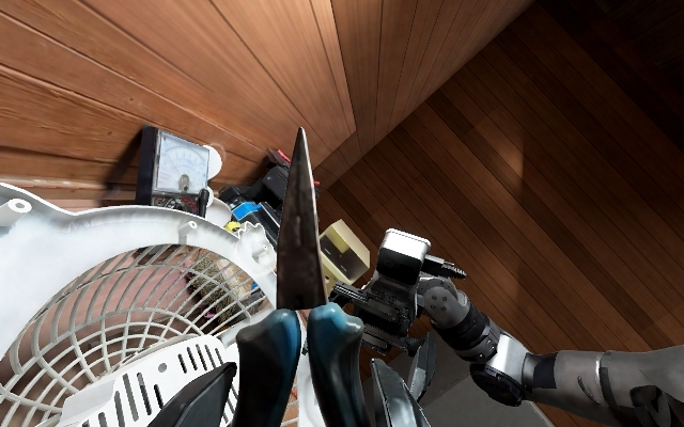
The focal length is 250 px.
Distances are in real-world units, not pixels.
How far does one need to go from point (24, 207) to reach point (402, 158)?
154.3cm

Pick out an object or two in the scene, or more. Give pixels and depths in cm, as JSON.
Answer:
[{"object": "white fan housing", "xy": [36, 237], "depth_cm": 12.6}, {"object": "long nose pliers", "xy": [337, 379], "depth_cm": 8.7}]

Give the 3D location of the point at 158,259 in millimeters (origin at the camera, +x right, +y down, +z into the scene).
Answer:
(-242, 61, 330)

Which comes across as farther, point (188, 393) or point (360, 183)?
point (360, 183)

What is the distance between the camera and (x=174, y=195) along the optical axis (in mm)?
327

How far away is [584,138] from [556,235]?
0.57m

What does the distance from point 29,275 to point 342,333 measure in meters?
0.15

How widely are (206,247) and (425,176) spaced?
145.8 centimetres

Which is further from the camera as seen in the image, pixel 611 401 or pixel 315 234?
pixel 611 401

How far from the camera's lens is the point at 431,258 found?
23.9 centimetres

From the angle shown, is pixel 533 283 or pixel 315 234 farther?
pixel 533 283

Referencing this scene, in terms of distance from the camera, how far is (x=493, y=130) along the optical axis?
1465 millimetres

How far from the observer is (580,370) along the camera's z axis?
26.0 cm

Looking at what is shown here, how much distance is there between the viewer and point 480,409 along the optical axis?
3.449 ft

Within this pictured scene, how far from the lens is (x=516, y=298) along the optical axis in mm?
1492

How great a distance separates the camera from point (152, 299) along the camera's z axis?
285 mm

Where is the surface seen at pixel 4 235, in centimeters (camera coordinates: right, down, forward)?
(-15.8, 1.0, 11.7)

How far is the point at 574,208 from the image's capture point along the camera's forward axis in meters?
1.43
